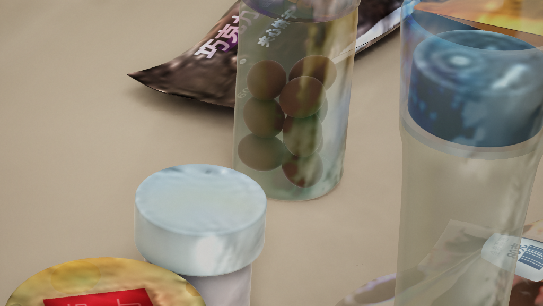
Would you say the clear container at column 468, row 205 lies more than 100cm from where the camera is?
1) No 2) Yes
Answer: 1
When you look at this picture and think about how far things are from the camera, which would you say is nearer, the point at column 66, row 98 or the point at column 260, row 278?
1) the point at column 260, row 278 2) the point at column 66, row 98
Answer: 1
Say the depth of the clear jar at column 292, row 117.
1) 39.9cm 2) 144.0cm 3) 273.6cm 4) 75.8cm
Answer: 4
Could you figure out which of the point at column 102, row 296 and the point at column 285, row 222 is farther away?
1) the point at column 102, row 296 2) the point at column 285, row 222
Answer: 2
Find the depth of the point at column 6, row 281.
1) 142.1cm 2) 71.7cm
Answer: 2
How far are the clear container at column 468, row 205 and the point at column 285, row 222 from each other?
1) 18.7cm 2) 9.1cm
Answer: 1
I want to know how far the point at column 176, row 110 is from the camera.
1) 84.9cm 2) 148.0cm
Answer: 1
